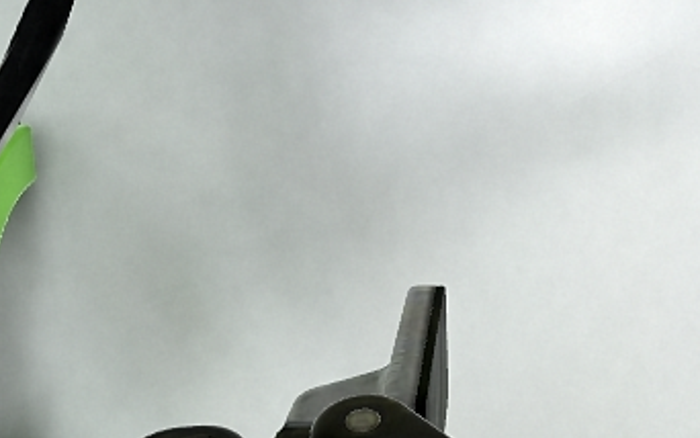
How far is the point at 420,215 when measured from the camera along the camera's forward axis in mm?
338

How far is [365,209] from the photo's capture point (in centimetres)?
33.8

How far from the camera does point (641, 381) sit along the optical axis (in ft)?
1.154

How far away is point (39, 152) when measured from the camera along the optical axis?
337 millimetres

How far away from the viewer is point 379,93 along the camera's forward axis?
1.073 feet

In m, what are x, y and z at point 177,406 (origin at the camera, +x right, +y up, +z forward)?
(-0.061, -0.067, 0.360)

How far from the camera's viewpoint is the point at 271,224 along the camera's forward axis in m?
0.341

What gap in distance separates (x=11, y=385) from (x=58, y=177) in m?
0.079

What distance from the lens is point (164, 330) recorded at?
353mm

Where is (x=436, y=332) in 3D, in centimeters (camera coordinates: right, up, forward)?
(1.3, -1.7, 13.7)

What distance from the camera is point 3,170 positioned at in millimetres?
311

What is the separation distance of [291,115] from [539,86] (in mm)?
88

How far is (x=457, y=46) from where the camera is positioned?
0.321m

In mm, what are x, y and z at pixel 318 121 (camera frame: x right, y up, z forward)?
(-10, 34, 331)
